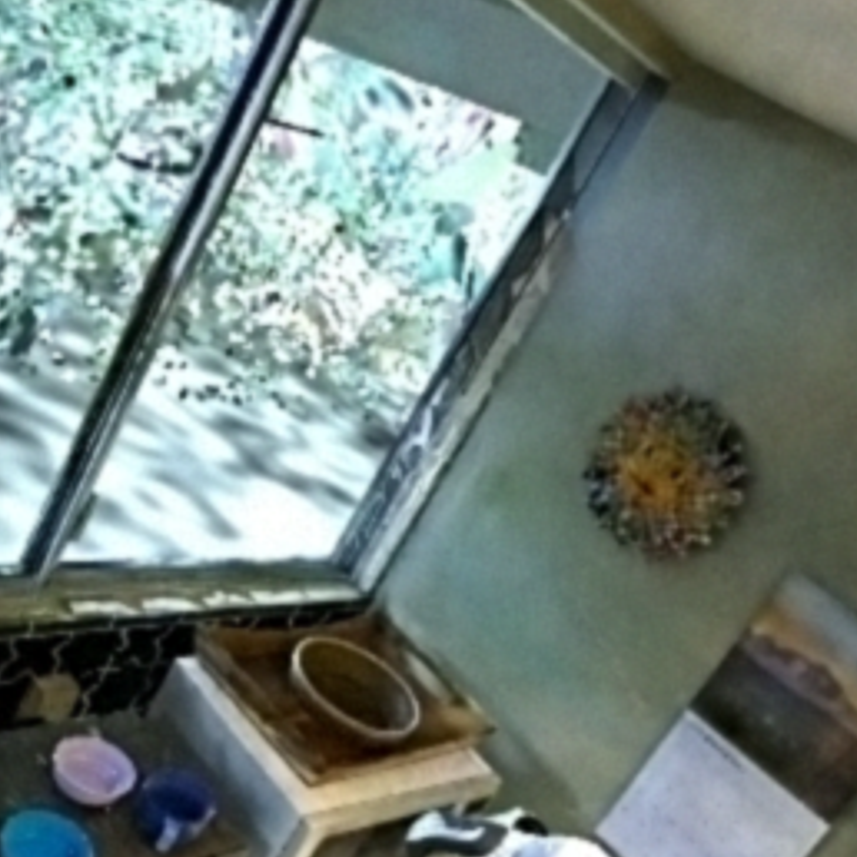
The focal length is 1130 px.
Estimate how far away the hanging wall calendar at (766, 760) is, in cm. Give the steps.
Real size ~ 29.3 cm
Opposite edges: (694, 700), (833, 816)
Size in pixels = sqrt((833 - 694)**2 + (816 - 700)**2) = 181 px
Distance from the camera = focal length * real size / size in pixels = 1130 * 29.3 / 181 = 182.9 cm
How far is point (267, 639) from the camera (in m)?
2.02
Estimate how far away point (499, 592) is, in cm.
223.2
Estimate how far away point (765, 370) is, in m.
1.92
